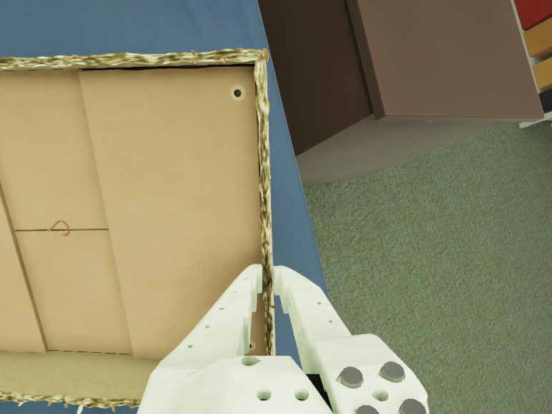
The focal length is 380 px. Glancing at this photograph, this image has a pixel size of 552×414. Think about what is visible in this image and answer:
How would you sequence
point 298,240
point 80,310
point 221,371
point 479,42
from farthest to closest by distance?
point 479,42
point 298,240
point 80,310
point 221,371

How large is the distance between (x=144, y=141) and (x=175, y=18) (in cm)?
26.8

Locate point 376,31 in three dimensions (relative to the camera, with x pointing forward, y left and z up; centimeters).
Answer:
(62.6, -16.4, 28.7)

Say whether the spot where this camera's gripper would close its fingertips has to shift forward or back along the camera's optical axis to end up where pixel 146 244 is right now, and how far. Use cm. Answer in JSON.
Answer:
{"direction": "forward", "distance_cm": 2.8}

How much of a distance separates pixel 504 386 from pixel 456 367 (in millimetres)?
334

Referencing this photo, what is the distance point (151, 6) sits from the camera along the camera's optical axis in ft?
1.227

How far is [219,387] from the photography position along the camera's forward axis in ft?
0.278

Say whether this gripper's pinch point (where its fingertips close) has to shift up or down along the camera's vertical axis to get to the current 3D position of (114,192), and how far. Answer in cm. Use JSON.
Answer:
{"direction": "up", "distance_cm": 3.3}

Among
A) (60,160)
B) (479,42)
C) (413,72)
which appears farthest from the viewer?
(479,42)

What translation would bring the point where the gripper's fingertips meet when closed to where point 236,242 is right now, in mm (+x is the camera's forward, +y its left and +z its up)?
(23, 30, 8)

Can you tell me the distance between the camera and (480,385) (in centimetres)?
161.1

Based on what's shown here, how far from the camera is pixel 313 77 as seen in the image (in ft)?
2.483

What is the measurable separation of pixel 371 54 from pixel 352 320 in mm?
980

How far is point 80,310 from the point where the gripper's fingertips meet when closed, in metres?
0.135

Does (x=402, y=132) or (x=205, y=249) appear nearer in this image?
(x=205, y=249)

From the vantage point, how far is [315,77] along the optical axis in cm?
75.3

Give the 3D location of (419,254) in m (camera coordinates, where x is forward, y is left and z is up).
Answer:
(1.580, -0.593, -0.198)

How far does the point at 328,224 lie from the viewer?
1369 millimetres

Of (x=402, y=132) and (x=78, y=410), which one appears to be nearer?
(x=78, y=410)

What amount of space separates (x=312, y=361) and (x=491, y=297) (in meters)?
1.974

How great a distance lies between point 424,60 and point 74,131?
65.6 centimetres

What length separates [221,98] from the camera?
6.51 inches

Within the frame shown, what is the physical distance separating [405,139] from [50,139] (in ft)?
2.715

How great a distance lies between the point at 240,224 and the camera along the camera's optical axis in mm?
185

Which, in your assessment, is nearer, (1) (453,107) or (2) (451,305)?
(1) (453,107)

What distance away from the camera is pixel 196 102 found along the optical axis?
16.7 centimetres

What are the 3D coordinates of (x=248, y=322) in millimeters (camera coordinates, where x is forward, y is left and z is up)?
(129, 9, -39)
